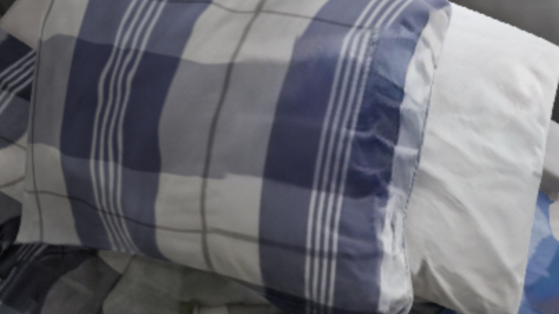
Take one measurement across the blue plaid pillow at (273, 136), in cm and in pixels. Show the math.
Actual size ≈ 54.2 cm
Edges: (31, 88), (418, 165)
Size in pixels = √((418 - 31)² + (165 - 88)²) = 395 px
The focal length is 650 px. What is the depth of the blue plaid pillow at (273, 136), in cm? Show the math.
Distance = focal length × actual size / size in pixels = 650 × 54.2 / 395 = 89.2 cm
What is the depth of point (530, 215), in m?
0.928
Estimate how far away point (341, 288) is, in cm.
80.2
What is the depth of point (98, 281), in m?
1.039
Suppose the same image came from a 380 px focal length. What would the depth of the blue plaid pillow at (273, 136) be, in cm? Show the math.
Distance = focal length × actual size / size in pixels = 380 × 54.2 / 395 = 52.1 cm
